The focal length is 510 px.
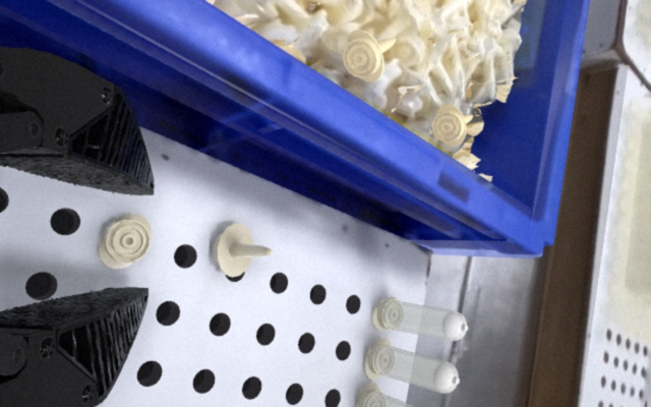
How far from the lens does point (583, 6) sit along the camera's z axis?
329mm

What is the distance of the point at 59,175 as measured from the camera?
154 millimetres

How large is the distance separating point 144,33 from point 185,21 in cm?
1.5

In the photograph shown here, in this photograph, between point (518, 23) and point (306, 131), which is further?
point (518, 23)

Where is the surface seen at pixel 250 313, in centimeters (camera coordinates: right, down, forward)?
(-3.4, 5.1, 23.4)

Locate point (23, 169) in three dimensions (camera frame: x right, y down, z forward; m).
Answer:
(-0.087, -0.010, 0.146)

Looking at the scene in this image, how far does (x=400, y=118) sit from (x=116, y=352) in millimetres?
192

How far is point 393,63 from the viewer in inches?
9.84

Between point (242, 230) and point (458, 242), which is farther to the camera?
point (458, 242)

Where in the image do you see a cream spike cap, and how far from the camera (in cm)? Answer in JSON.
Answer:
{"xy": [121, 241], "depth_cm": 19.4}

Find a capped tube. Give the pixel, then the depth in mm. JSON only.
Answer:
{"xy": [405, 367], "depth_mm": 251}

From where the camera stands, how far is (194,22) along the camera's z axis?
16.6 centimetres

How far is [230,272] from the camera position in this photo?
8.71 inches

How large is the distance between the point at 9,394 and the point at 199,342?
0.368 feet

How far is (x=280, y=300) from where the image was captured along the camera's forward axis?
244mm

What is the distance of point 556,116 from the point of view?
0.991 ft

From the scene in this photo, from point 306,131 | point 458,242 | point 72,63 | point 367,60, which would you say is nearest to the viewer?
point 72,63

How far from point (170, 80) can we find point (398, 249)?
161mm

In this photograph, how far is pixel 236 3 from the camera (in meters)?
0.190
